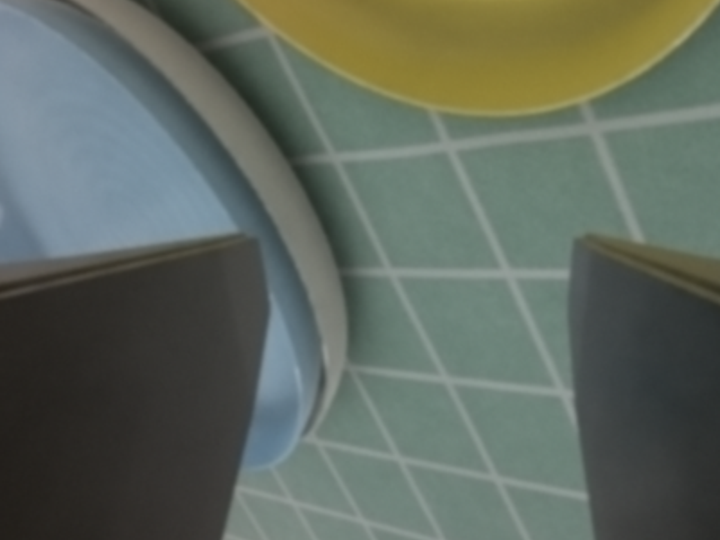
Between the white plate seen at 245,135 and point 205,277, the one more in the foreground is point 205,277.
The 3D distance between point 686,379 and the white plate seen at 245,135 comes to twenty-six centimetres.
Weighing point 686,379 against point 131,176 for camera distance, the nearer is point 686,379.
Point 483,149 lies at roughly twenty-seven centimetres from the camera.
